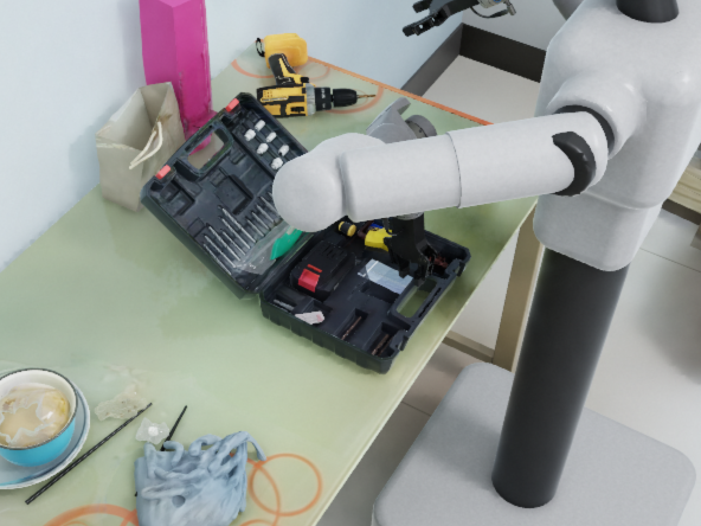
Pick the farther one: the spot at (514,287) or the black drill battery pack near (329,257). Answer: The spot at (514,287).
Pick the farther one: the spot at (423,436) or the spot at (577,408). Answer: The spot at (423,436).
Pick the farther one: the spot at (420,107) or the spot at (548,270). Answer: The spot at (420,107).
Depth to the spot at (547,315), please. Answer: Around 1.69 meters.
Please determine how far apart the spot at (547,315) and the black drill battery pack near (329,257) are. Answer: Around 0.36 meters.
